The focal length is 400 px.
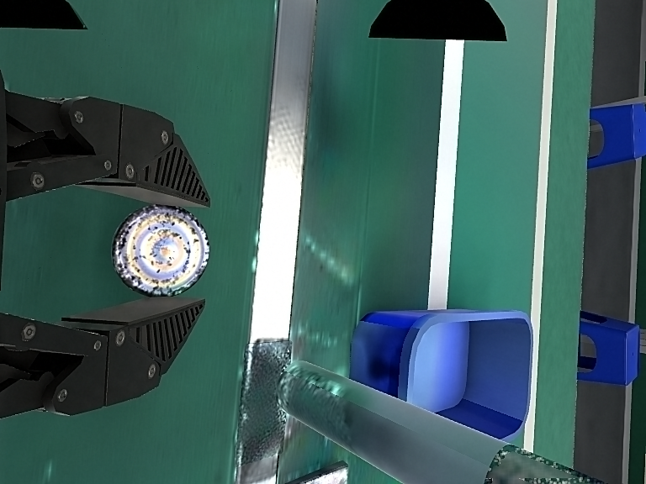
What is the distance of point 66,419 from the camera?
23.0cm

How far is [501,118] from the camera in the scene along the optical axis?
1.816 ft

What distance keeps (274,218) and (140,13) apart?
0.527ft

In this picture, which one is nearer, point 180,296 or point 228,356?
point 180,296

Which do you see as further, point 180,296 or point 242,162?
point 242,162

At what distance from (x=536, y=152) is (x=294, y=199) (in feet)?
1.566

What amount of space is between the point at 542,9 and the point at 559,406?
672 mm

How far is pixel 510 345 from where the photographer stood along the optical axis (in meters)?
0.462

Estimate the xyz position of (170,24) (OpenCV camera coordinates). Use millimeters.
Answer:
(-101, -144, 264)

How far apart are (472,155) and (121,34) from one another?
40.8 centimetres

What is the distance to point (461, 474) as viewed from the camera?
0.194 m

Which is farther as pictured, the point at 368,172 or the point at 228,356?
the point at 368,172

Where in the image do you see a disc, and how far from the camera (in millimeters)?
(146, 255), 193 millimeters

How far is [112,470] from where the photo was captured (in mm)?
246

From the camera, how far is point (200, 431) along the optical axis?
0.923ft

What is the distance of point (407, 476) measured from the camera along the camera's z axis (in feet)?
0.714

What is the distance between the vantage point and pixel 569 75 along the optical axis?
0.720 meters

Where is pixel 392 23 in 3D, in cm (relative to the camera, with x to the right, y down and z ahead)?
(0.3, -0.9, 1.7)
